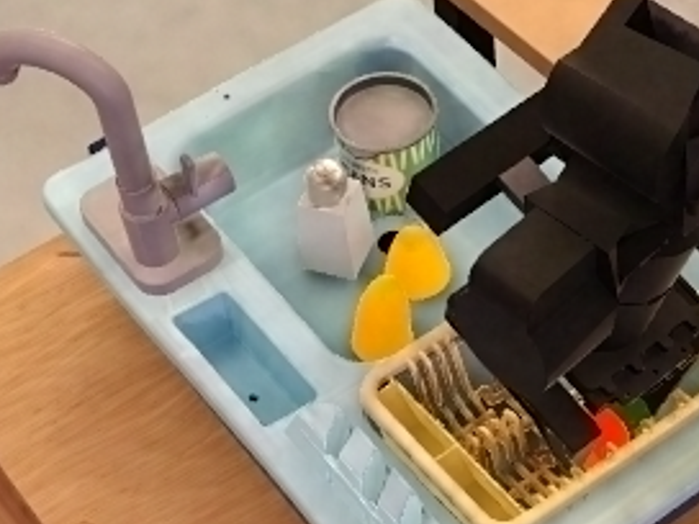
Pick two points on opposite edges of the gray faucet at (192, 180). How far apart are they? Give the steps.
Real size ≈ 3.6 cm
Edge pixels: (169, 194), (225, 162)
Size in the image = √((225 - 169)² + (194 - 162)²) = 64 px
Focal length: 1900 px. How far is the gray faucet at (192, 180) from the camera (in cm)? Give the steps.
Depth = focal length × real size / size in the image = 1900 × 3.6 / 64 = 106.9 cm
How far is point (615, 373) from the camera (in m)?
0.932
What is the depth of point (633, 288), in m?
0.871
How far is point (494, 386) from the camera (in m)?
1.072
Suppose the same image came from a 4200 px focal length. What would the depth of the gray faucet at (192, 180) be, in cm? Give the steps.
Depth = focal length × real size / size in the image = 4200 × 3.6 / 64 = 236.2 cm
